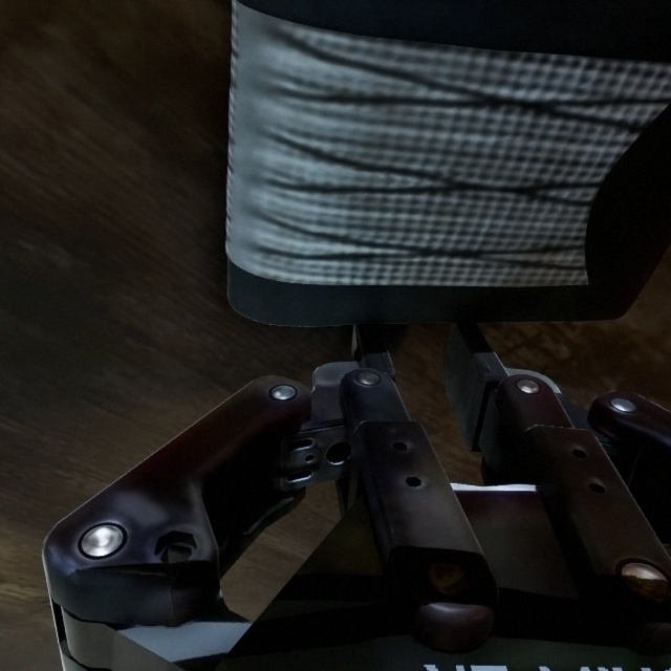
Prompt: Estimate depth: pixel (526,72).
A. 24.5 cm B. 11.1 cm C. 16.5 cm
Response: B. 11.1 cm

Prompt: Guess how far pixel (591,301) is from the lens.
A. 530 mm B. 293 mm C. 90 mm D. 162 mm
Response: D. 162 mm

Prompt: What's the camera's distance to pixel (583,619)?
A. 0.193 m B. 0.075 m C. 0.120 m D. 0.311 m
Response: B. 0.075 m

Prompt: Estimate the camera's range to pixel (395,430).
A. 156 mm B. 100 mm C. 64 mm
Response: B. 100 mm

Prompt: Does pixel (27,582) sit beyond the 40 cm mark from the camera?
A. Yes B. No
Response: B. No

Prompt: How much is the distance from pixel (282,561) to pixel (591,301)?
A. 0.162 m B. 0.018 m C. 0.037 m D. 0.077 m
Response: A. 0.162 m

